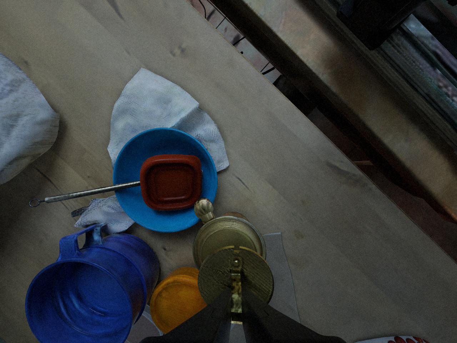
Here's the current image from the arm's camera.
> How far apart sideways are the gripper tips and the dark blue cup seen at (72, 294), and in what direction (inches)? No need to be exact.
Left 8 in
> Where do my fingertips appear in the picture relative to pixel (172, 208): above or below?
Below
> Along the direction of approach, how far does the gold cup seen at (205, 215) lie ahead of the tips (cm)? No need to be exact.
Roughly 5 cm
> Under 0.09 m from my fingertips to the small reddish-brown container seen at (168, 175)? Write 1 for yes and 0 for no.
0
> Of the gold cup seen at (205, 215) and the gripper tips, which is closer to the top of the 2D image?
The gold cup seen at (205, 215)
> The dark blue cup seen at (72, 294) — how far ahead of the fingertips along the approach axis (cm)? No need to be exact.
Roughly 9 cm
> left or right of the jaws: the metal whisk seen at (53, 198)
Left
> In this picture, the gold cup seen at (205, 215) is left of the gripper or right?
Left
